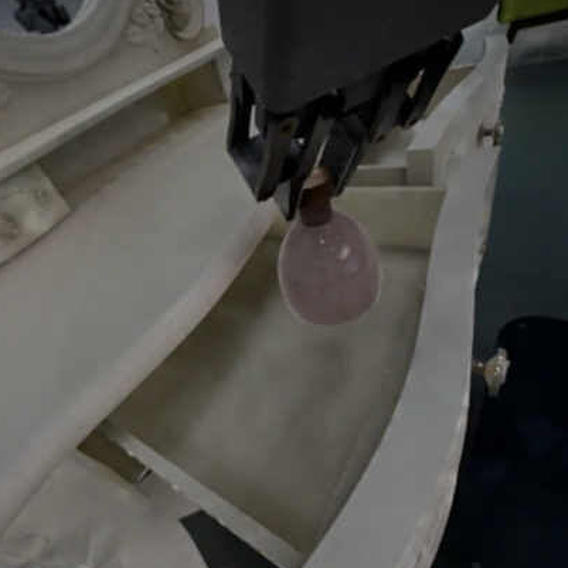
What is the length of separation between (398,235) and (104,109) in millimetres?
438

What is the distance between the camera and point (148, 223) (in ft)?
1.204

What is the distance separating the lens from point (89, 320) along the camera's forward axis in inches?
10.15

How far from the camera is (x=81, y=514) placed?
0.756ft

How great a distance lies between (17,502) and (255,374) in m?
0.217

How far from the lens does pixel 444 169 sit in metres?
0.445

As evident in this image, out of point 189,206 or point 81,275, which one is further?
point 189,206

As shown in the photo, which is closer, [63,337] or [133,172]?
[63,337]

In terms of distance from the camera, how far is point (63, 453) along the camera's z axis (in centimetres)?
19.3

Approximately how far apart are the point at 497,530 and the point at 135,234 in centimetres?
63.0

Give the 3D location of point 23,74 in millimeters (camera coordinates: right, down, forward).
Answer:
(-374, -299, 480)

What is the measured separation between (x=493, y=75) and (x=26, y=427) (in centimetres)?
65.7

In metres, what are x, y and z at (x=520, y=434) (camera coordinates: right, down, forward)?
(0.387, 0.249, 0.590)

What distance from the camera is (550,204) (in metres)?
1.375

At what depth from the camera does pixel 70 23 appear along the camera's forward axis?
0.546m

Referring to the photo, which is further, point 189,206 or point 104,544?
point 189,206

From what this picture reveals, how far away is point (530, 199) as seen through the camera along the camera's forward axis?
1429 millimetres
